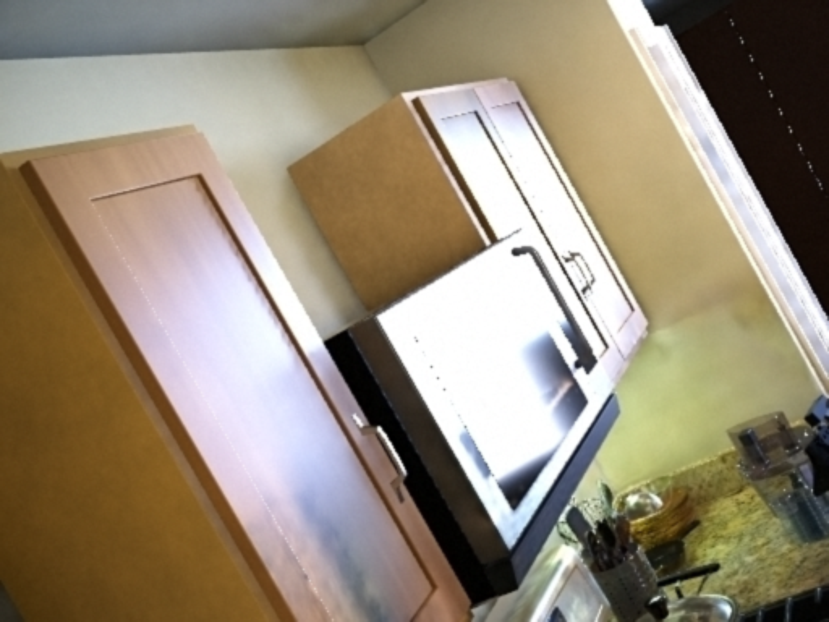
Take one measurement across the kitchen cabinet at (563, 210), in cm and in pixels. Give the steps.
True size ≈ 72.4 cm
Endpoints: (492, 84), (636, 341)
Apparent size = √((636 − 492)² + (341 − 84)²) = 295 px
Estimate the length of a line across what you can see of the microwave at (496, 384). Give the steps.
True size ≈ 36.5 cm
Endpoints: (435, 277), (553, 484)
Apparent size = √((553 − 435)² + (484 − 277)²) = 238 px
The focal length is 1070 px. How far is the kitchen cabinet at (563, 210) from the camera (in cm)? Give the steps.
Depth = focal length × true size ÷ apparent size = 1070 × 72.4 ÷ 295 = 262.6 cm
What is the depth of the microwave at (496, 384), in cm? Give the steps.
Depth = focal length × true size ÷ apparent size = 1070 × 36.5 ÷ 238 = 164.1 cm
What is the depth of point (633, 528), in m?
2.756
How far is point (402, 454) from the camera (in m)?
1.444
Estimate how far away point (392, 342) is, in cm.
141.6
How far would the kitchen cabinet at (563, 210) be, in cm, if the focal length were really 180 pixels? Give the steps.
Depth = focal length × true size ÷ apparent size = 180 × 72.4 ÷ 295 = 44.2 cm
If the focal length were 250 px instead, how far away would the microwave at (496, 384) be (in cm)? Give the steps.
Depth = focal length × true size ÷ apparent size = 250 × 36.5 ÷ 238 = 38.3 cm
